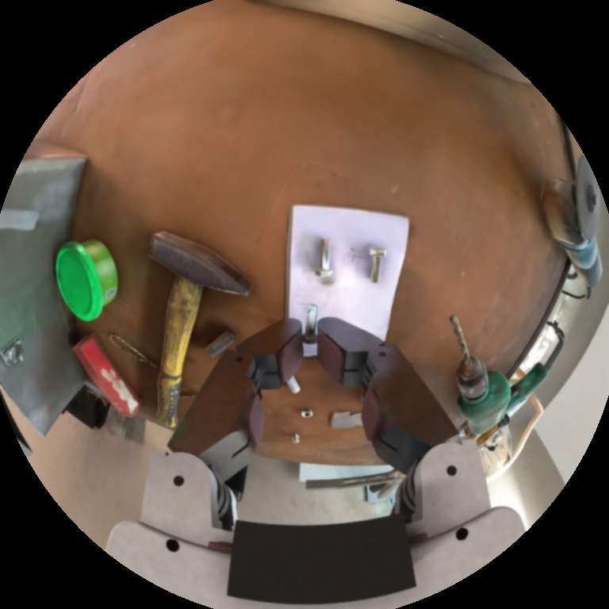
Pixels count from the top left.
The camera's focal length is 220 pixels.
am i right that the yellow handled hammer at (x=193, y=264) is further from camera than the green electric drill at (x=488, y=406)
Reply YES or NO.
NO

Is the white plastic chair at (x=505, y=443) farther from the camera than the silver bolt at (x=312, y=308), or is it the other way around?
the white plastic chair

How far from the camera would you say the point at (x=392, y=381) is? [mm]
105 mm

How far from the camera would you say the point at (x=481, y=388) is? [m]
0.19 m

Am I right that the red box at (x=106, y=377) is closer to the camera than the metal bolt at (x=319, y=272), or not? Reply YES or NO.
NO

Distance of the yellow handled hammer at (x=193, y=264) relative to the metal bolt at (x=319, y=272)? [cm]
11 cm

